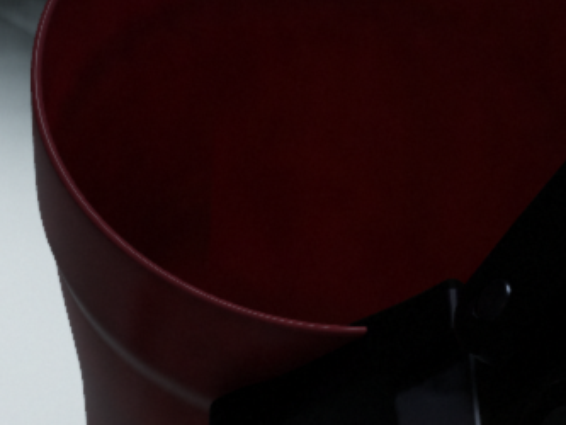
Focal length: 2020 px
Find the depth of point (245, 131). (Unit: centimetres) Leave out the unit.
29.8

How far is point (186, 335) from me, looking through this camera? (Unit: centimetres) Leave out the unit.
22.9

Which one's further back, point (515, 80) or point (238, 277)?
point (238, 277)

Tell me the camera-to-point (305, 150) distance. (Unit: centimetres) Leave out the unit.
30.2

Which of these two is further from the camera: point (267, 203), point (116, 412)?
point (267, 203)

